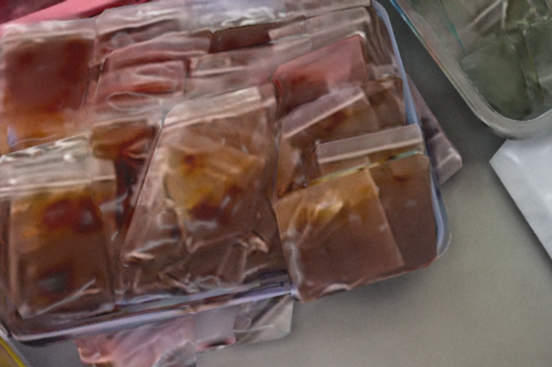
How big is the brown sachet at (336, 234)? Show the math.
True span ≈ 10.0 cm
Endpoints: (283, 251), (432, 206)
Span in pixels = √((432 - 283)² + (251 - 206)²) = 156 px
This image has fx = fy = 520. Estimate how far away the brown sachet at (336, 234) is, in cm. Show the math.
Distance = focal length × true span / span in pixels = 520 × 10.0 / 156 = 33.3 cm
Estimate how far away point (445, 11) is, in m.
0.424
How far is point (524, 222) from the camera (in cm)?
38.3
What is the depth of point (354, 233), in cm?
33.1
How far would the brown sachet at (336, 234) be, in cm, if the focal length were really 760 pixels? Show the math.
Distance = focal length × true span / span in pixels = 760 × 10.0 / 156 = 48.7 cm
